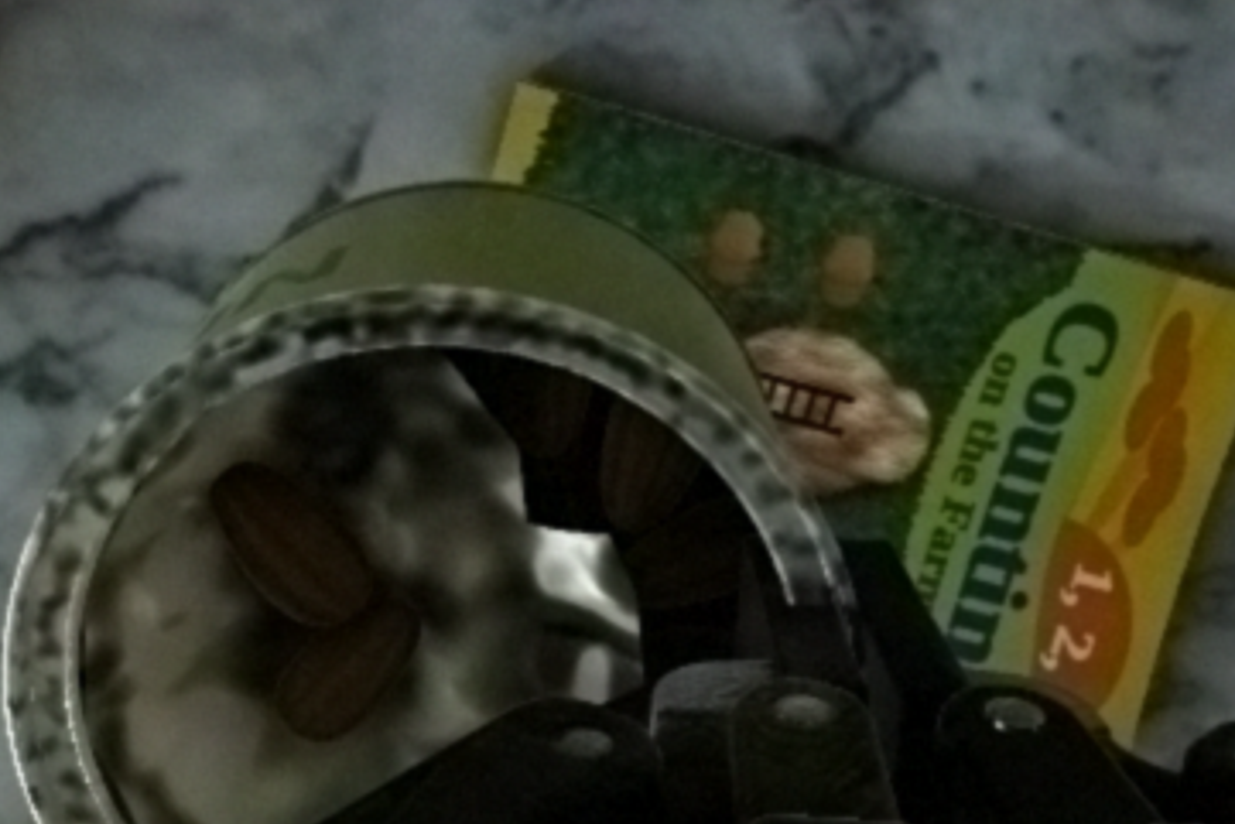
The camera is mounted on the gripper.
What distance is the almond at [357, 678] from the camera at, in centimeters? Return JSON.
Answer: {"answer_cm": 16.7}
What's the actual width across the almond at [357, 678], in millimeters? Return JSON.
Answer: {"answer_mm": 10}
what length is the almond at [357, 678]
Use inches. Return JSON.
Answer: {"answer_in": 0.8}
